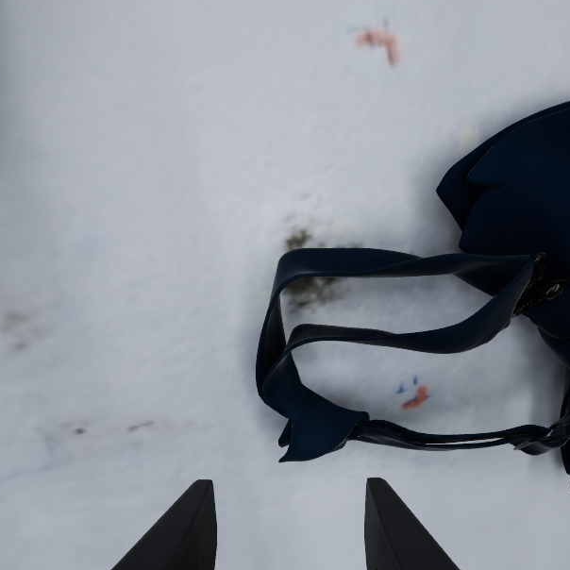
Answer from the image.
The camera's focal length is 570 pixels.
1. Nearer to camera: pixel (200,538), or pixel (544,313)? Use a full sentence.
Between pixel (544,313) and pixel (200,538), the nearer to the camera turns out to be pixel (200,538).
2. What is the depth value of the dark navy bow tie at (544,231)? Use a full sentence.
The range from the camera to the dark navy bow tie at (544,231) is 134mm.
3. What's the as-the-crow-flies distance from pixel (200,538) to the dark navy bow tie at (544,231)? Use a full sentence.
The real-world distance between pixel (200,538) and the dark navy bow tie at (544,231) is approximately 101mm.
4. What distance is pixel (510,279) from the camera at? Use a full sentence.
Relative to the camera, pixel (510,279) sits at a depth of 131mm.
5. Estimate how far from the lens pixel (296,333) is. Use a full sentence.
The camera is separated from pixel (296,333) by 144mm.
6. Estimate depth: pixel (446,195). Use a full sentence.
The distance from the camera to pixel (446,195) is 130mm.
7. What is the depth value of pixel (325,270)? Use a full sentence.
From the viewpoint of this photo, pixel (325,270) is 133mm away.
